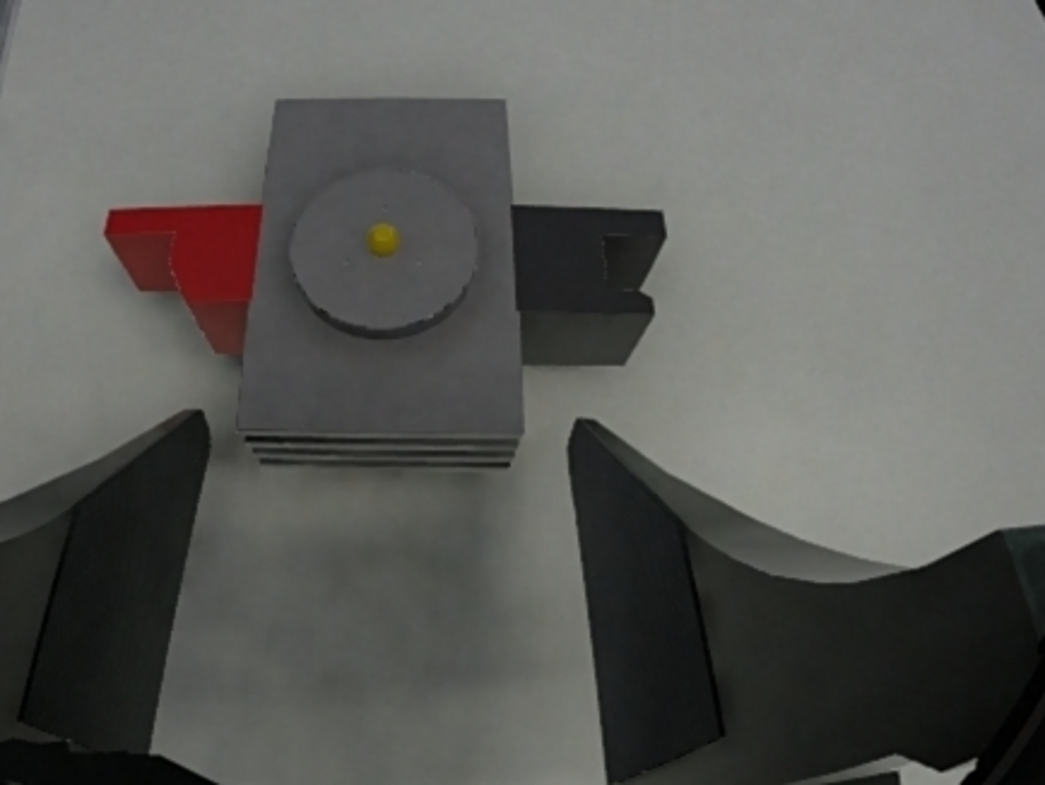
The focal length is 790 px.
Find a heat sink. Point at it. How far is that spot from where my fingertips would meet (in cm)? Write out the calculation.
Where the fingertips would meet: at (382, 409), depth: about 14.9 cm
Heat sink: at (422, 292), depth: about 14.5 cm
Ahead = object depth - fingertip depth = 14.5 - 14.9 = -0.4 cm
Right of the fingertips: about 0.7 cm
Down from the fingertips: about -2.2 cm
Straight-line distance = sqrt(ahead^2 + right^2 + down^2) = sqrt((-0.4)^2 + 0.7^2 + (-2.2)^2) = 2.3 cm
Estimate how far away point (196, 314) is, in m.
0.155
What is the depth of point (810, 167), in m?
0.194
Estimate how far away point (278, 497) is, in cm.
18.0
